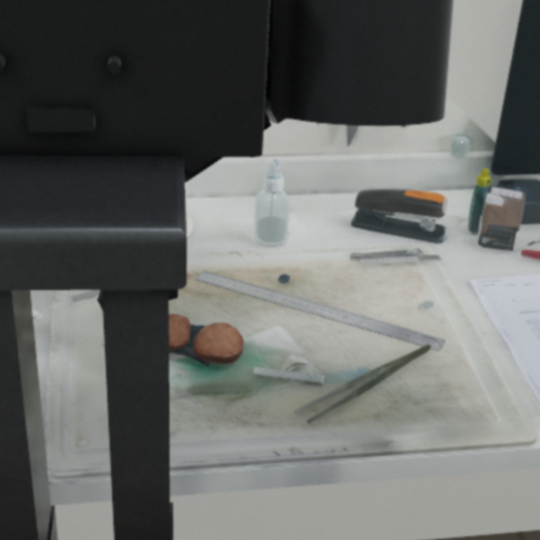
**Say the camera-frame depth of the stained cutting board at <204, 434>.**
3.4 ft

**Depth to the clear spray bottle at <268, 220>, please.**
4.5 ft

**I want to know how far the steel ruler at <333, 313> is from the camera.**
4.0 ft

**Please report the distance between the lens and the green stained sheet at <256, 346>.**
3.8 ft

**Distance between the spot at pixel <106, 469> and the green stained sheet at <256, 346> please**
0.8 ft

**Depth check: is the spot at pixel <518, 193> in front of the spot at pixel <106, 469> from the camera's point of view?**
no

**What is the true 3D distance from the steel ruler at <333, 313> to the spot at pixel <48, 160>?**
2.1 ft

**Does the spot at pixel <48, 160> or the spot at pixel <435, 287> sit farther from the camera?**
the spot at pixel <435, 287>

